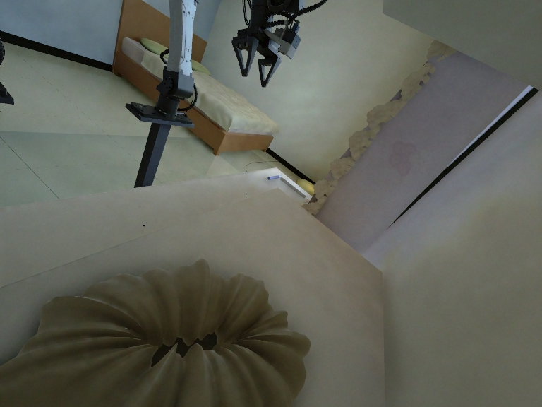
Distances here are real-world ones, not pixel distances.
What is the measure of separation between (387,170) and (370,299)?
0.390 ft

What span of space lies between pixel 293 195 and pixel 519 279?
72.7cm

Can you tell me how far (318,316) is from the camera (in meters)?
0.105

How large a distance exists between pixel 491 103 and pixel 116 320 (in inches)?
10.69

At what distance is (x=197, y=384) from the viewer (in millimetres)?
44

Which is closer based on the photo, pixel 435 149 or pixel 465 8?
pixel 465 8

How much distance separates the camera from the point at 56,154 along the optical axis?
130.5 centimetres

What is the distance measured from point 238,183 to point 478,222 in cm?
56.9

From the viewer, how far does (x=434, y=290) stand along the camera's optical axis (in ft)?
0.366

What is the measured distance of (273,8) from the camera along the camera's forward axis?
1.569 ft

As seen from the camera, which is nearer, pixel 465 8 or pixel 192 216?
pixel 465 8

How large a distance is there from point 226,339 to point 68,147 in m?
1.943

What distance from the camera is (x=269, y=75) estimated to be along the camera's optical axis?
1.893 feet

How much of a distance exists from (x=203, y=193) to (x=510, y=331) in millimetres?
502

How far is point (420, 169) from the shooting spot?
0.646 ft

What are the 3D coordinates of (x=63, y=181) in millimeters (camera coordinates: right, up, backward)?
(-1176, 122, -1182)

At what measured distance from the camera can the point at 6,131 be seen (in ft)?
4.072

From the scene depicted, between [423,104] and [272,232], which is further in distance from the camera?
[423,104]

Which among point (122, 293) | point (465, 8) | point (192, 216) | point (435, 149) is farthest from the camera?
point (192, 216)

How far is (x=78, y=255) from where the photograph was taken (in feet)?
0.868

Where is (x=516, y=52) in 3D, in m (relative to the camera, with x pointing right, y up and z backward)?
(0.125, 0.077, -0.106)

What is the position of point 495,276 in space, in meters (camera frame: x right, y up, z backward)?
(0.094, -0.031, -0.087)

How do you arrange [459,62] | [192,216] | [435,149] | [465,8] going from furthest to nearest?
[192,216] → [435,149] → [459,62] → [465,8]
